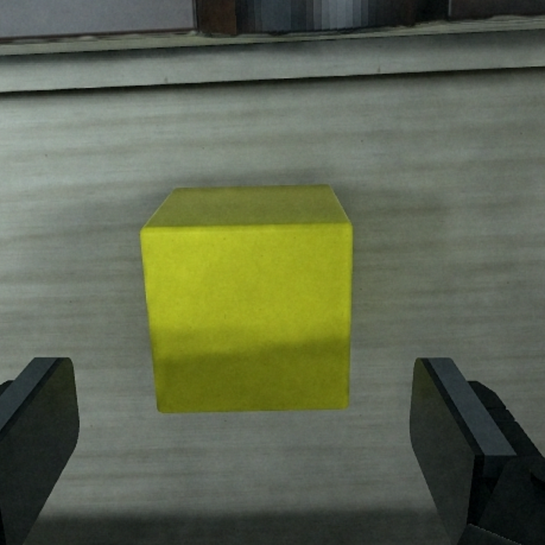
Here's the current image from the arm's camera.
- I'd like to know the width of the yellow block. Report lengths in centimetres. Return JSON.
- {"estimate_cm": 4.9}
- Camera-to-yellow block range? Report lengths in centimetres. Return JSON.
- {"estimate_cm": 13.8}
